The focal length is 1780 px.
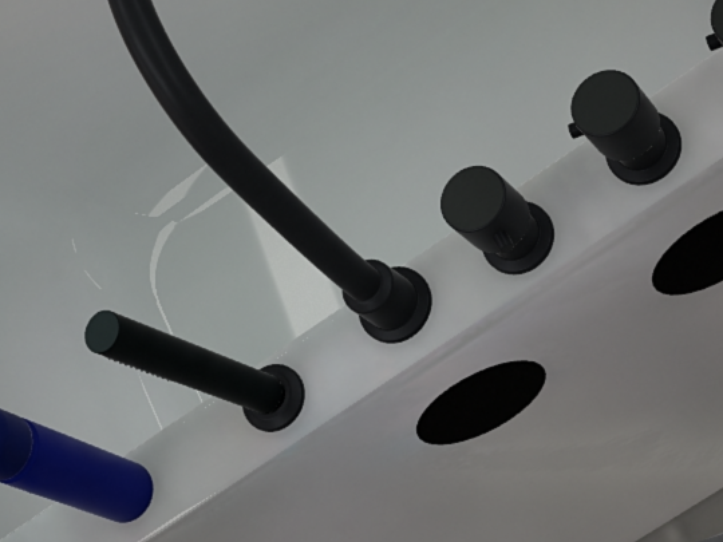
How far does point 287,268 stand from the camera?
184.5cm

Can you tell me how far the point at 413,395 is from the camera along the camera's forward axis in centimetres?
123.0

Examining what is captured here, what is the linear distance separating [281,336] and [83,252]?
10.45 inches

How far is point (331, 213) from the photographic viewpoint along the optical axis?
184.2cm

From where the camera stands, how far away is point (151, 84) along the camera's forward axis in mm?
1020

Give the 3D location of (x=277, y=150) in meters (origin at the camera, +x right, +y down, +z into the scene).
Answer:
(-0.089, -0.129, 1.897)

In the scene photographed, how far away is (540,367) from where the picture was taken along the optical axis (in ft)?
4.190

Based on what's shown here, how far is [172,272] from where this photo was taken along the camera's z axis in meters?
1.910

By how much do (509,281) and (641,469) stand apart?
412 mm

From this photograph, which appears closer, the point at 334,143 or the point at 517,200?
the point at 517,200

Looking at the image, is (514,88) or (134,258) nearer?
(514,88)

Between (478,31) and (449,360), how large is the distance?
0.695 m

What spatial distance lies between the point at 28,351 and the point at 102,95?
0.275 meters

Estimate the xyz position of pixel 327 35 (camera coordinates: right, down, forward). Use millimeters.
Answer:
(-36, -247, 1867)

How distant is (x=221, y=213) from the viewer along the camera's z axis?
1.905 m

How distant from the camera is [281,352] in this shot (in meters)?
1.243

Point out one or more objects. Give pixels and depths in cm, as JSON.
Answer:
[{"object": "blue bottle", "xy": [79, 485], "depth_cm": 118.1}, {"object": "black curved faucet spout", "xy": [391, 304], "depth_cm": 116.9}]

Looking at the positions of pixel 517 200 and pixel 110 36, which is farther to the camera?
pixel 110 36
